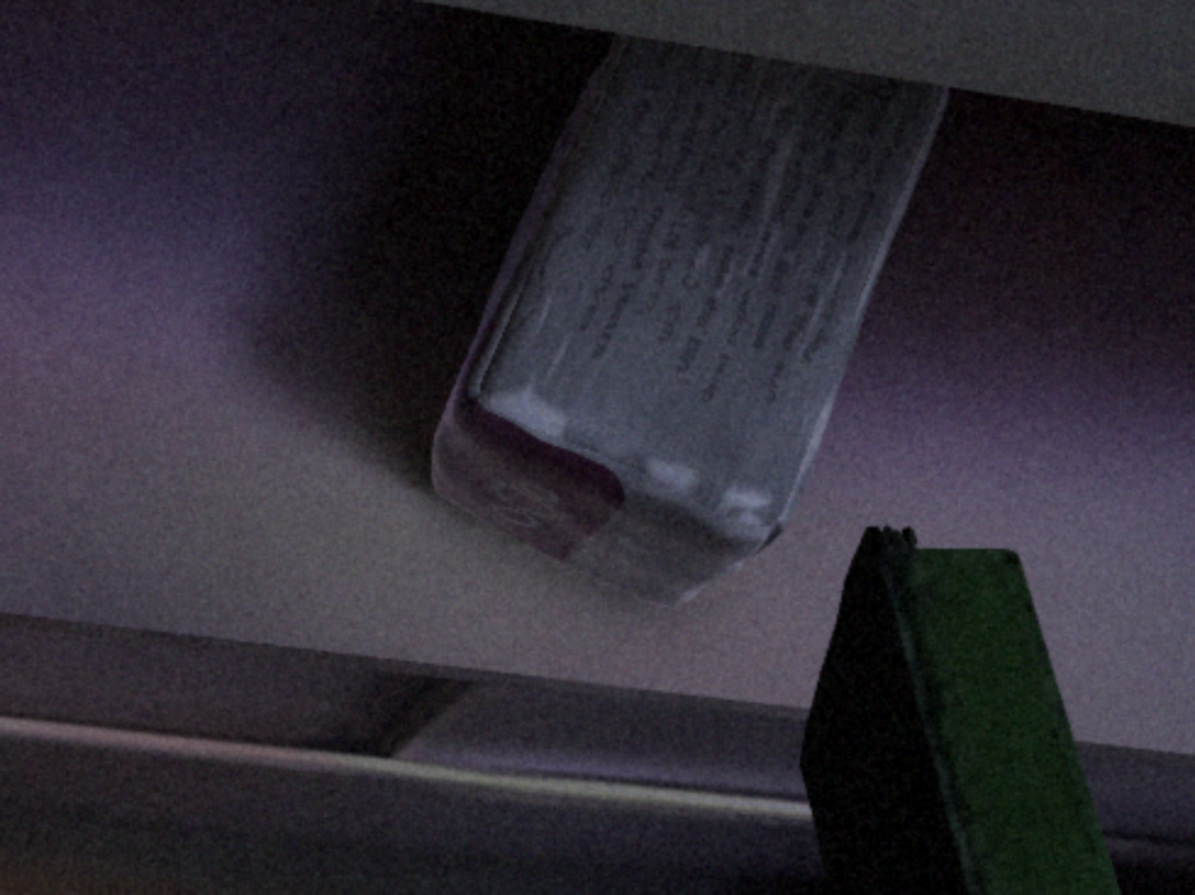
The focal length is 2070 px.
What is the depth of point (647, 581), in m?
0.406
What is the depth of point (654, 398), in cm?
35.8
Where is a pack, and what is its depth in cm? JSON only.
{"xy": [720, 379], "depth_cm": 36.0}
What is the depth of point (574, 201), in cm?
37.0
